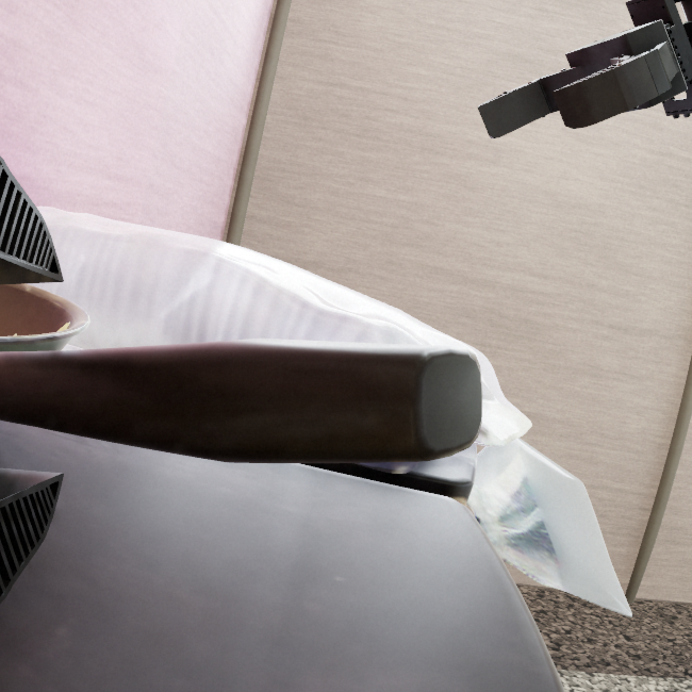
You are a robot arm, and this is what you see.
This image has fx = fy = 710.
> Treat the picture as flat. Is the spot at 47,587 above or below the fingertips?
below
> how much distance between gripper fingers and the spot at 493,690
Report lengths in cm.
16.7 cm
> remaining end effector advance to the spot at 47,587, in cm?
2.3 cm
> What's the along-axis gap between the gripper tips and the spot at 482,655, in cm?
5.8 cm
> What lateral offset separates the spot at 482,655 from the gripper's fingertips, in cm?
right: 12.8 cm
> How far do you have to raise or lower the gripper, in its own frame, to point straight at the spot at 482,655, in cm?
down: 9.6 cm
